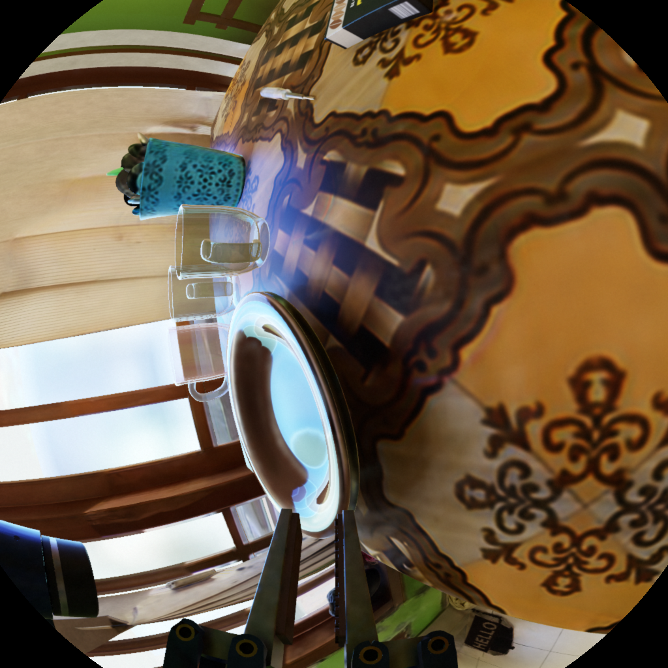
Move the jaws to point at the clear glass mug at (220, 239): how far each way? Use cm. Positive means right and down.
(-10, -12)

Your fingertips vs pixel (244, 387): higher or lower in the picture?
lower

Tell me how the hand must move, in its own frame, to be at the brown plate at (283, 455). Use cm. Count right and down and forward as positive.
(-5, 9, 16)

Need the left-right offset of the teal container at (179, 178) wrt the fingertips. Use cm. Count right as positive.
-18

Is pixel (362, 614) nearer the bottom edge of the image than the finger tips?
yes

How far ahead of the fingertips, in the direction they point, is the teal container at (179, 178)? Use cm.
23

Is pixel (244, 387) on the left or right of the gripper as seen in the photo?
left

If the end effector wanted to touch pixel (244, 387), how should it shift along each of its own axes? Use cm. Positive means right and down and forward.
(-9, 3, 20)

